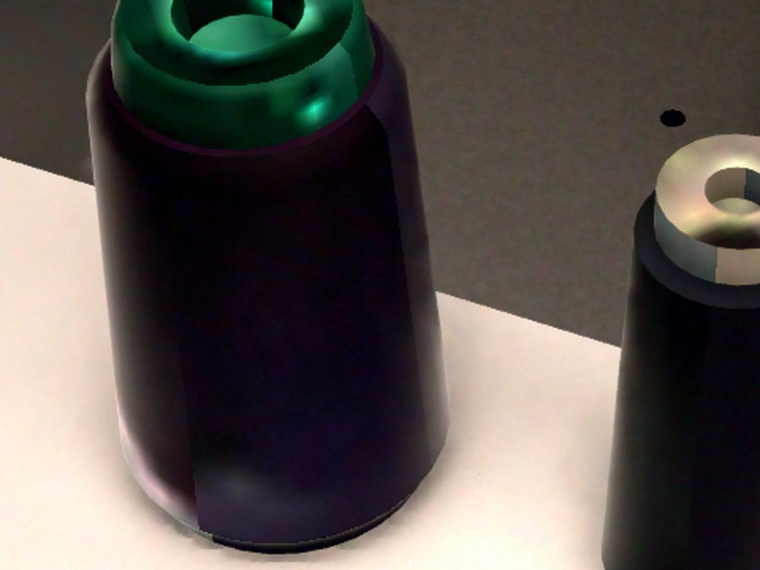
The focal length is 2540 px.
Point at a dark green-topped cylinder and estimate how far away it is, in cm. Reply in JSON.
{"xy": [252, 141], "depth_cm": 42.8}
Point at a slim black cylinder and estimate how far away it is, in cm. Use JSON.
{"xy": [729, 385], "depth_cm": 43.2}
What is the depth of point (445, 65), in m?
1.279
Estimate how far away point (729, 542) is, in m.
0.461
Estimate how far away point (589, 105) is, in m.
1.260
